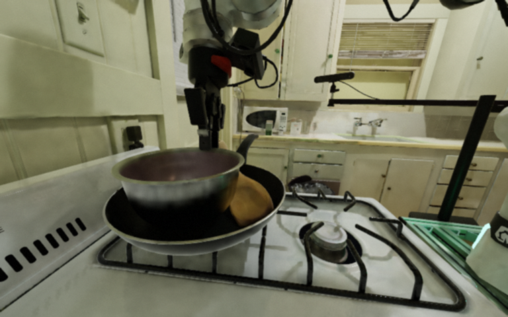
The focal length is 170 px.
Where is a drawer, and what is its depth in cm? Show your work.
Position in the image: (303, 168)
Edges: (292, 169), (341, 172)
Span in pixels = √((341 - 292)² + (172 - 169)²) = 49 px
Real span ≈ 45.1 cm
Distance from the camera = focal length · real span / span in pixels = 170 · 45.1 / 49 = 156.5 cm
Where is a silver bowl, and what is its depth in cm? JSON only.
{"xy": [169, 178], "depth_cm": 32.5}
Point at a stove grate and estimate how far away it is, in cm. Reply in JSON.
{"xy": [362, 287], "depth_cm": 19.4}
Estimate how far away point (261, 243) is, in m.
0.23
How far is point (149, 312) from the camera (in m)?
0.17
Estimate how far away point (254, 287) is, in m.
0.20
